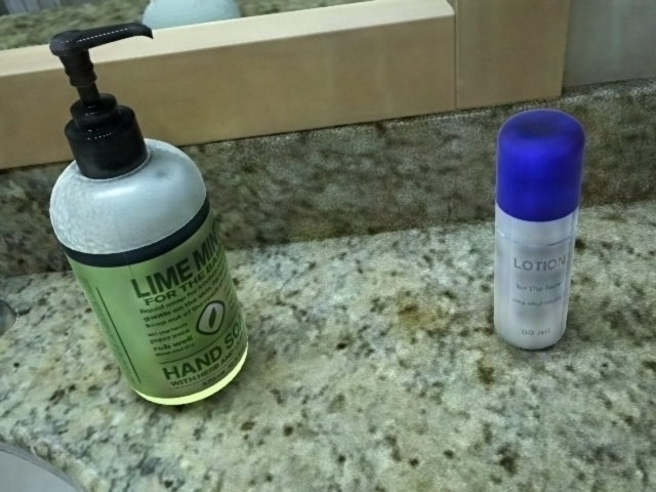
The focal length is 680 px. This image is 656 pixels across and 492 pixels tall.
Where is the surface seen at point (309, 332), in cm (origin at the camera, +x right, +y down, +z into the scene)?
(-1.0, 4.8, 37.5)

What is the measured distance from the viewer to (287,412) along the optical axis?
1.099ft

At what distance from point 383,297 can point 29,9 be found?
9.63 inches

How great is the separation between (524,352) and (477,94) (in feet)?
0.47

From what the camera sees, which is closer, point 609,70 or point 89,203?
point 89,203

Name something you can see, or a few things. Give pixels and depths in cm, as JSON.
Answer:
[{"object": "green soap bottle", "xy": [167, 252], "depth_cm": 28.4}, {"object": "lotion bottle", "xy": [540, 308], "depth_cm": 32.5}]

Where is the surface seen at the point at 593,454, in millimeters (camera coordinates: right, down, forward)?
(116, 91, 296)

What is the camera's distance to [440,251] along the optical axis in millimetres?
415

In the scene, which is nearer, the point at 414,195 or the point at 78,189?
the point at 78,189

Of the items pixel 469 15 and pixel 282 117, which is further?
pixel 282 117

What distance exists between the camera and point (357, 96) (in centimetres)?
37.5

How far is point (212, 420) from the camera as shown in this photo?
337 mm

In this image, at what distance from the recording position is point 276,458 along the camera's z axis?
0.32m

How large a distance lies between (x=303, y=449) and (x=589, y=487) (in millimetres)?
125

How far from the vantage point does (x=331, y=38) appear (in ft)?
1.16

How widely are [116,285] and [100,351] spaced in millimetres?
114

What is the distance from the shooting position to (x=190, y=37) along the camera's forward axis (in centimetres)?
35.9

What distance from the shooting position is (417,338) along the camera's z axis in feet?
1.19
